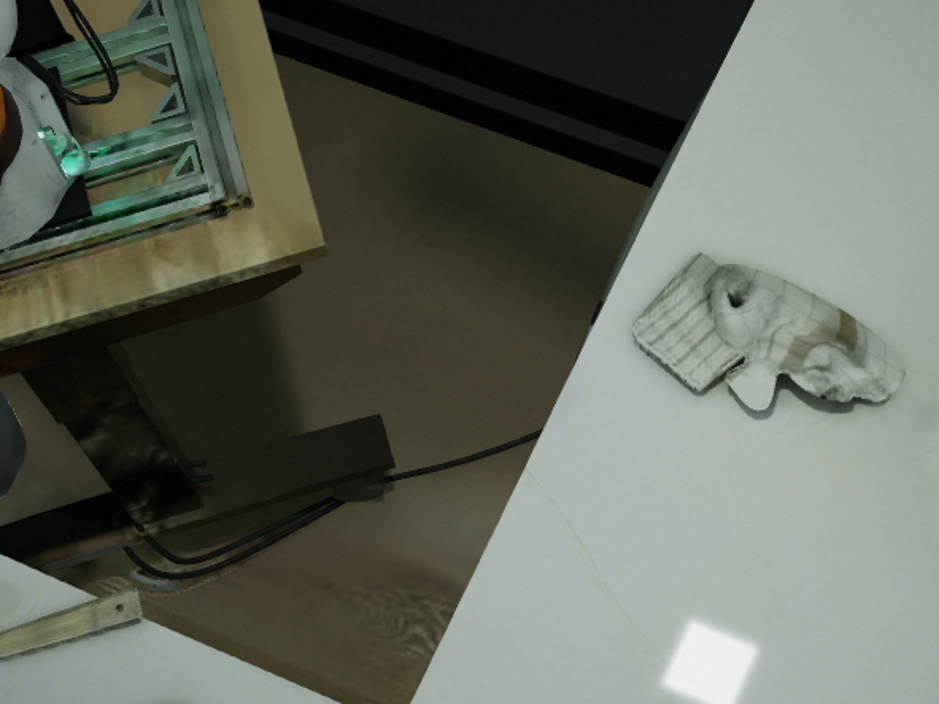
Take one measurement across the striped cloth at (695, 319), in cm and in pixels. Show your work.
Physical size ≈ 9.5 cm
Endpoints: (662, 289), (740, 359)
Apparent size = √((740 - 662)² + (359 - 289)²) = 105 px
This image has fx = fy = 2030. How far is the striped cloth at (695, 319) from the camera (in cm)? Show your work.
Depth = focal length · physical size / apparent size = 2030 · 9.5 / 105 = 183.7 cm
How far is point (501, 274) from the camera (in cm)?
284.7
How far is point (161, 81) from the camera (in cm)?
218.2
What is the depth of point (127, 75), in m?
2.196
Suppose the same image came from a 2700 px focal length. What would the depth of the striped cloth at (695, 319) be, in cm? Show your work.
Depth = focal length · physical size / apparent size = 2700 · 9.5 / 105 = 244.3 cm
